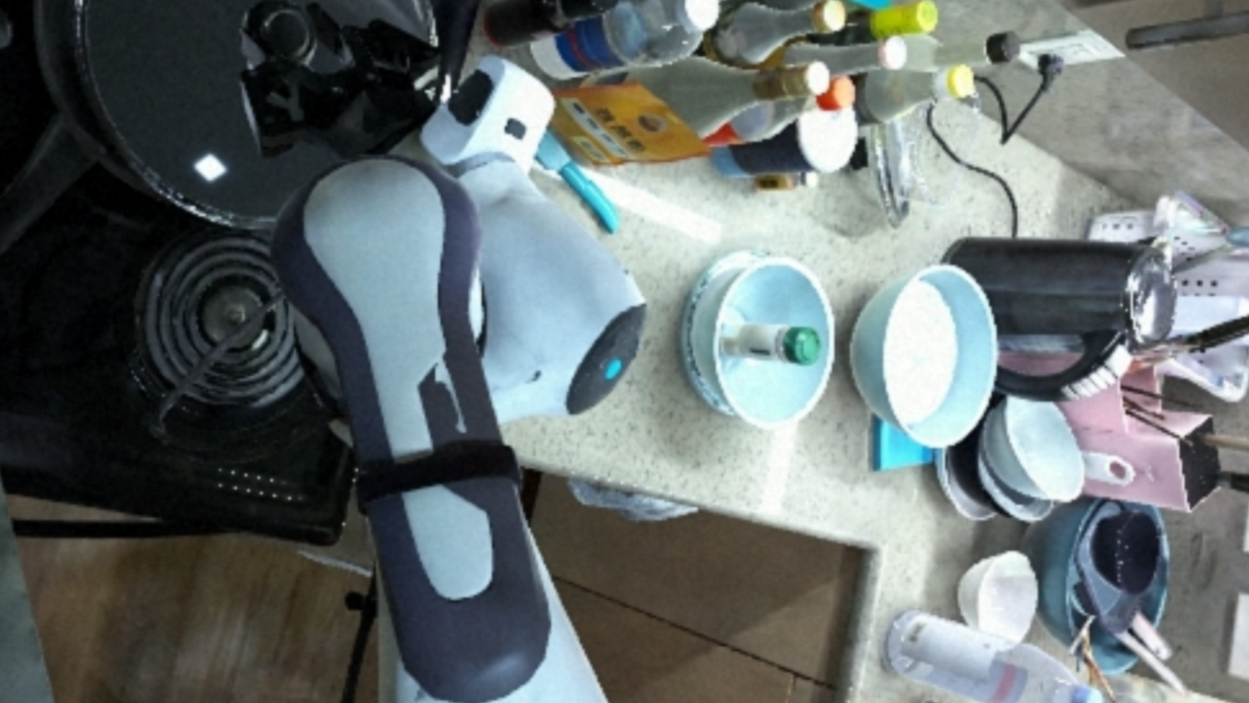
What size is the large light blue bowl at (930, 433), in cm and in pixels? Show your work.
True size ≈ 20.9 cm
Edge pixels: (923, 267), (923, 445)
Size in the image = 445 - 267 = 178 px
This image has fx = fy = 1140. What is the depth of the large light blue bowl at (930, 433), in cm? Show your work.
Distance from the camera = focal length × true size / size in the image = 1140 × 20.9 / 178 = 133.9 cm
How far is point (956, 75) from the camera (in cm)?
111.4
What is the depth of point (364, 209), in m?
0.512
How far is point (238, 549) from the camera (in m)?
1.864
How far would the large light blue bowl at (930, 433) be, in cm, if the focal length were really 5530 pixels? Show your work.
Distance from the camera = focal length × true size / size in the image = 5530 × 20.9 / 178 = 649.3 cm
